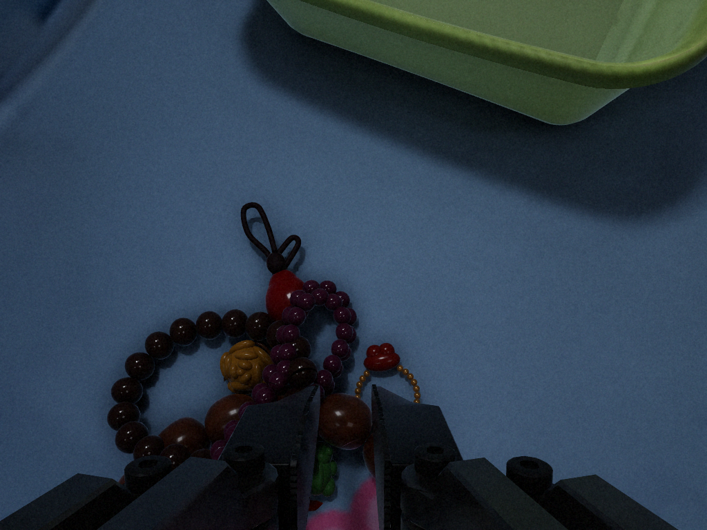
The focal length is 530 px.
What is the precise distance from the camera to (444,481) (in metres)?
0.07

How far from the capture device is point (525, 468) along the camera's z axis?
7.3cm

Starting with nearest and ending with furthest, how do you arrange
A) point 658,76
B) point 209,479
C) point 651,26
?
point 209,479
point 658,76
point 651,26

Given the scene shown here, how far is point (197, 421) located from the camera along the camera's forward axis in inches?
6.81

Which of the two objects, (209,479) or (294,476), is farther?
(294,476)

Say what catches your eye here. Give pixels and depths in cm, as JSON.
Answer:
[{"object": "dark purple bead bracelet", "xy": [308, 298], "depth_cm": 17.8}, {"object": "dark brown bead bracelet", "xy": [160, 345], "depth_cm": 18.4}, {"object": "red charm", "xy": [289, 281], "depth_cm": 18.6}]

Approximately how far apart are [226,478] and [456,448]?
0.135ft

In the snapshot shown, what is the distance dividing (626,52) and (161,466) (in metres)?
0.21

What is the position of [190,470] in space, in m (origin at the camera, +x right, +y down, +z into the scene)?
(-0.020, 0.026, 0.066)

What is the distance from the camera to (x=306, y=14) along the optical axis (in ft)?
0.68

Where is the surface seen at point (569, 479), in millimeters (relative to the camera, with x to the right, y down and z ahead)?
(26, 26, 64)

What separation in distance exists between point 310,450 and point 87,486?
2.23 inches

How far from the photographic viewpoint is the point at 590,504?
58 mm

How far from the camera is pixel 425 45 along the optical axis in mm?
184

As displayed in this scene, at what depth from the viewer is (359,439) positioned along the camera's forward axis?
0.535 ft

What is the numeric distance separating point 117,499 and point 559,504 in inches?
2.09

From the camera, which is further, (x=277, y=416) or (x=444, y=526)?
(x=277, y=416)

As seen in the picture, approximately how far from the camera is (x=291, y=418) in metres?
0.10
